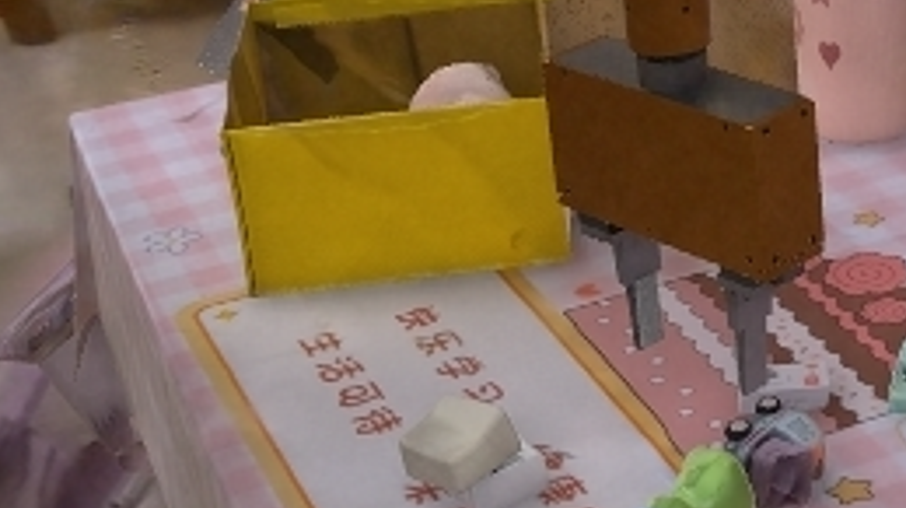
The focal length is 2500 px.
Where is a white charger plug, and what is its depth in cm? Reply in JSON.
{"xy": [515, 478], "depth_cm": 133.7}
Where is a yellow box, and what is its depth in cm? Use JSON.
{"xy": [351, 187], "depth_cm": 156.9}
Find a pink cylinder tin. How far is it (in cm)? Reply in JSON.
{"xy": [844, 92], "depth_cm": 172.7}
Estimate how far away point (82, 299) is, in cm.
194.8
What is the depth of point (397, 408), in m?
1.45
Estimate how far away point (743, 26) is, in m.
1.78
